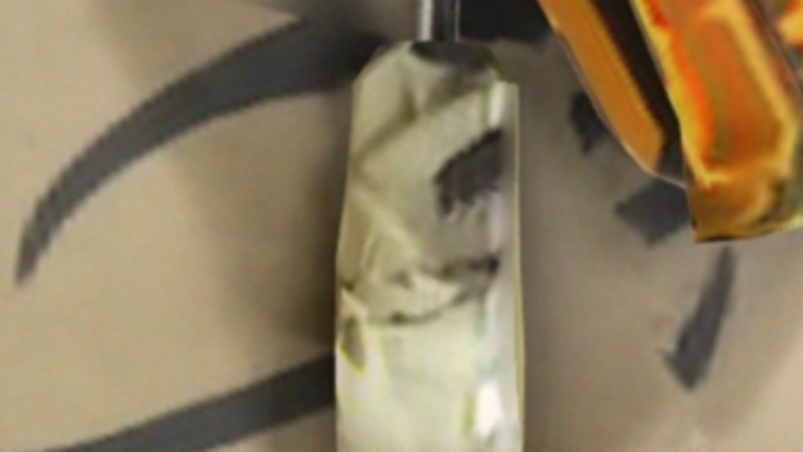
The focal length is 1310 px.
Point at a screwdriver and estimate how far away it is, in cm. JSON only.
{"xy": [445, 361], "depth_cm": 19.5}
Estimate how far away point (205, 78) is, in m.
0.216
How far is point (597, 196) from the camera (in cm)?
22.1
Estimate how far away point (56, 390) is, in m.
0.227
